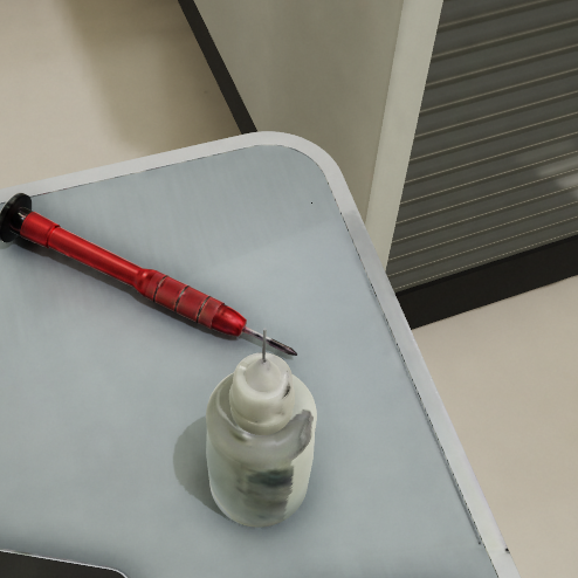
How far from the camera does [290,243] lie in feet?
1.219

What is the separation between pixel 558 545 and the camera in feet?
1.921

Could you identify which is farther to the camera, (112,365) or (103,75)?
(103,75)

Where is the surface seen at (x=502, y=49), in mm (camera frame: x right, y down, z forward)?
(96, -107, 459)

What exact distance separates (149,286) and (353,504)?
99 millimetres

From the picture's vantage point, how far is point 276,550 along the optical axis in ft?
1.018

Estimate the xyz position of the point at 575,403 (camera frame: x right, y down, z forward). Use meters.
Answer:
(0.178, 0.071, 0.636)

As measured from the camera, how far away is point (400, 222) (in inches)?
21.65

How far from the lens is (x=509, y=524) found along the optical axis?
0.591 m

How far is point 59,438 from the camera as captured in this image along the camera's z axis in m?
0.327

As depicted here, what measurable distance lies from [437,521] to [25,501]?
0.415 feet

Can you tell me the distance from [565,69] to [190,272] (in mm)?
229

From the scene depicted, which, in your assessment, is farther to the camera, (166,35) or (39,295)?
(166,35)

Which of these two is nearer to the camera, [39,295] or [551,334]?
[39,295]

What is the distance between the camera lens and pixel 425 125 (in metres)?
0.482

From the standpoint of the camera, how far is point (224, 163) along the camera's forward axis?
391 mm

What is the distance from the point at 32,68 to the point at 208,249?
0.457 meters
